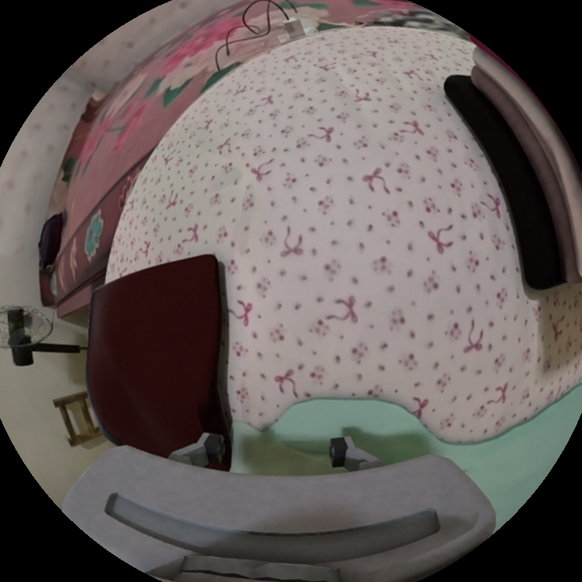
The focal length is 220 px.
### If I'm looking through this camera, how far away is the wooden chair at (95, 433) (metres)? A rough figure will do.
Approximately 0.74 m

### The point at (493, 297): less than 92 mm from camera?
No

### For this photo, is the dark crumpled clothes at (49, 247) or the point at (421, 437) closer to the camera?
The point at (421, 437)

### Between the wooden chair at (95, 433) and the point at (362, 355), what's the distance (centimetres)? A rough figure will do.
Approximately 163 cm

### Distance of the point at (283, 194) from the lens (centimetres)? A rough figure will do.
Approximately 21 cm

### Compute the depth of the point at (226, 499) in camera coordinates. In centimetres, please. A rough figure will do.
Approximately 6 cm

